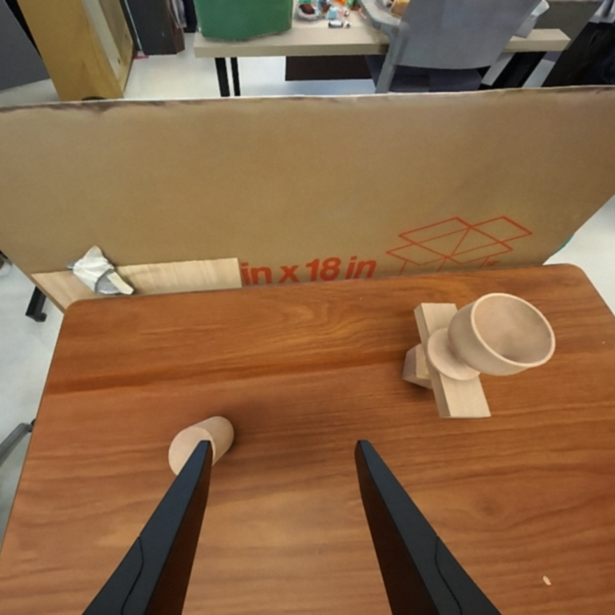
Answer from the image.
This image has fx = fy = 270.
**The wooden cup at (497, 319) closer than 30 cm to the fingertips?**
yes

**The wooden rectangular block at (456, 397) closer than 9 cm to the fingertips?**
no

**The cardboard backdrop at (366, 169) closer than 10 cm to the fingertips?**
no

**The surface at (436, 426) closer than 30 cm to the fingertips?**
yes

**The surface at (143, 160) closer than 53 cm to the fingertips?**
yes

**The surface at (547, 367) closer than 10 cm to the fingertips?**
no

